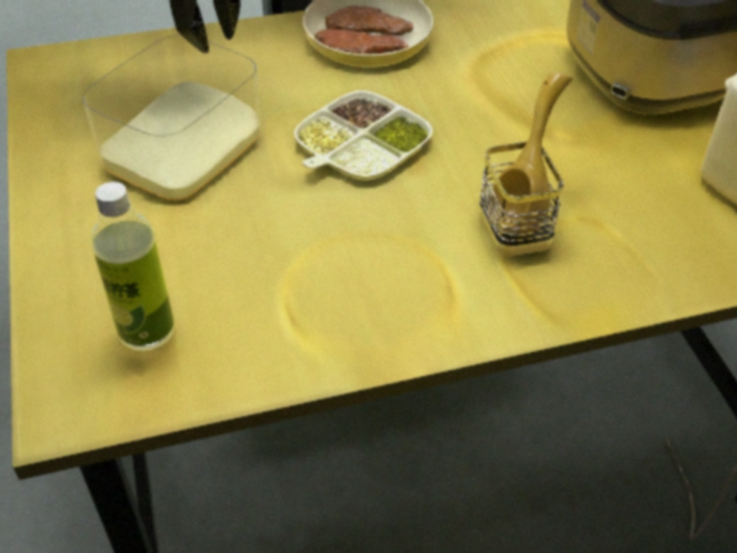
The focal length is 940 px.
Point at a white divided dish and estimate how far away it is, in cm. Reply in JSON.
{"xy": [326, 111], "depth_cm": 135.8}
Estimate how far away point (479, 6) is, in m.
1.609
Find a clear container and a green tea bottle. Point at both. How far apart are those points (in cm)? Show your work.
Clear container: pixel (223, 69), depth ≈ 131.8 cm
Green tea bottle: pixel (125, 266), depth ≈ 96.1 cm
Difference in the image plane ≈ 28.2 cm
Depth difference = 131.8 - 96.1 = 35.7 cm
Distance = √(difference in the image plane² + depth difference²) = √(28.2² + 35.7²) = 45.5 cm
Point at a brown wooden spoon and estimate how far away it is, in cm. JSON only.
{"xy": [527, 183], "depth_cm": 119.5}
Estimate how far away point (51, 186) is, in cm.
125.8
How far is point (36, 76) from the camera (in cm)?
143.4
